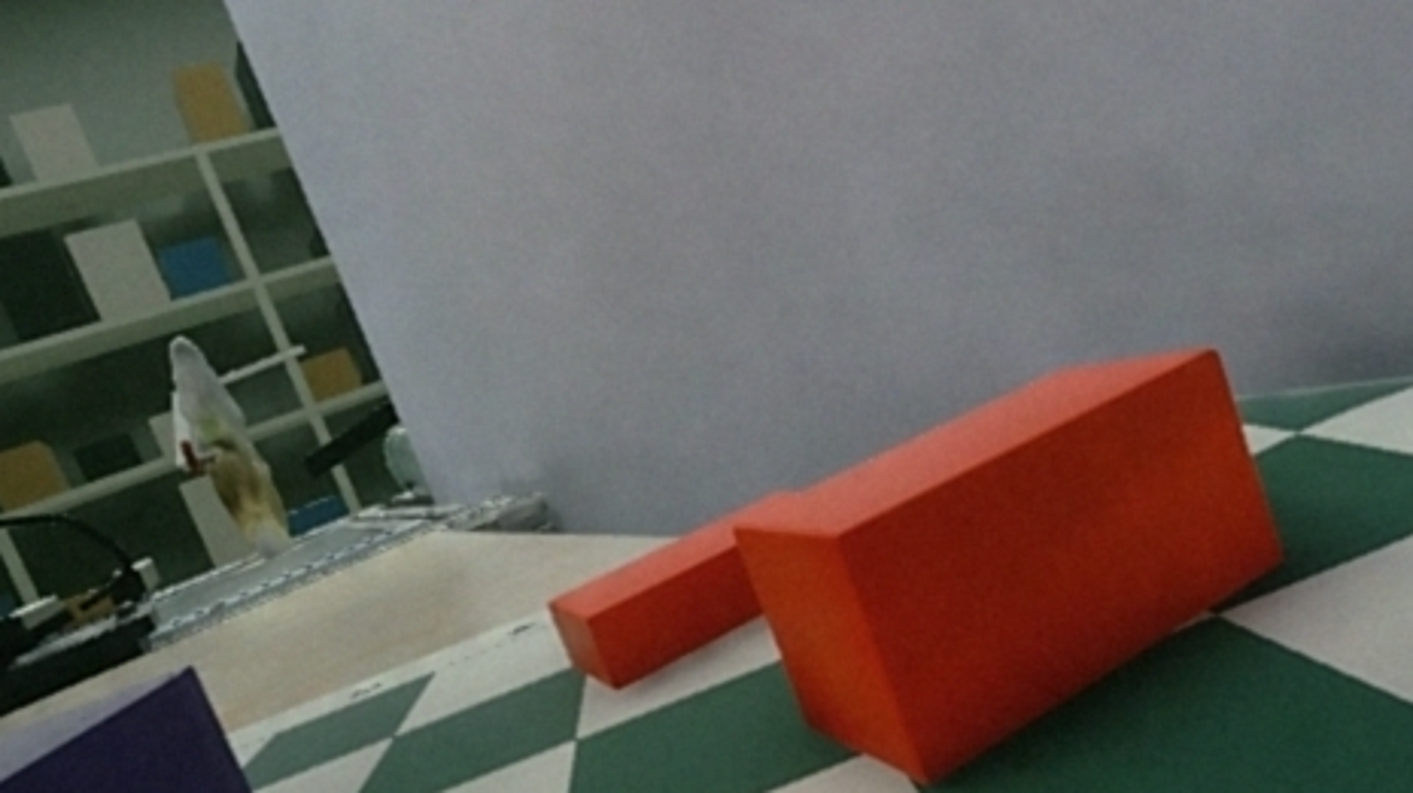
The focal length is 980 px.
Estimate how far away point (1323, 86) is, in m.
0.161
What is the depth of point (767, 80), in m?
0.276
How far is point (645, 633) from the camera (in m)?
0.153
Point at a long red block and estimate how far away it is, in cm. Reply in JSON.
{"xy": [1043, 527], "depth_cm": 9.6}
